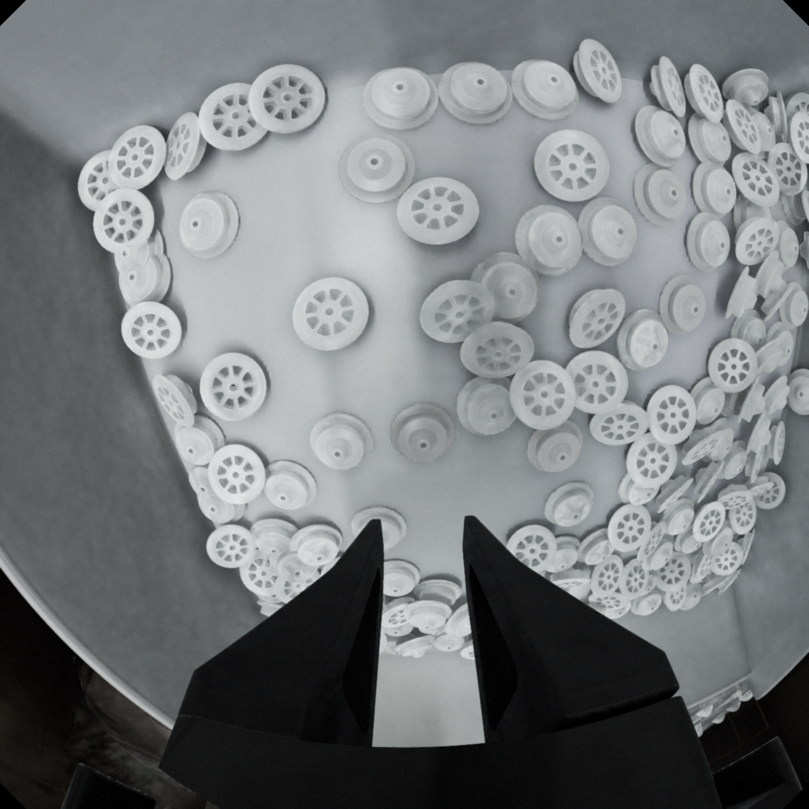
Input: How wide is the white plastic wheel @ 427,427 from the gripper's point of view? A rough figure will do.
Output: ~0.03 m
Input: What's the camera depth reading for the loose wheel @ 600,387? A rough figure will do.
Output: ~0.14 m
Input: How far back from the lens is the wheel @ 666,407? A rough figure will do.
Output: ~0.15 m
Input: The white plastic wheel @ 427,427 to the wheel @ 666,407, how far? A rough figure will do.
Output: ~0.11 m
